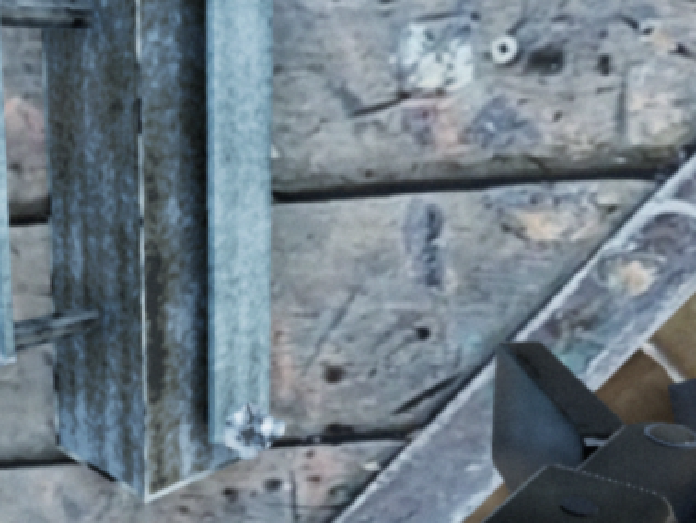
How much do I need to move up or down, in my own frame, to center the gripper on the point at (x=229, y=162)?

Around 3.1 cm up, I think.

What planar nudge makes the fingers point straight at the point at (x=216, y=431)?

The move is 0.8 cm to the left and 4.1 cm down.

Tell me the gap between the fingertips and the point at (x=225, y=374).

7.3 cm.

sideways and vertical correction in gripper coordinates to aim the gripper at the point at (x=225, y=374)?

The in-plane displacement from the gripper axis to the point at (x=225, y=374) amounts to 0.5 cm to the left and 2.6 cm down.

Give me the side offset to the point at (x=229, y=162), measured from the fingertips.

My estimate is 0.4 cm to the left.

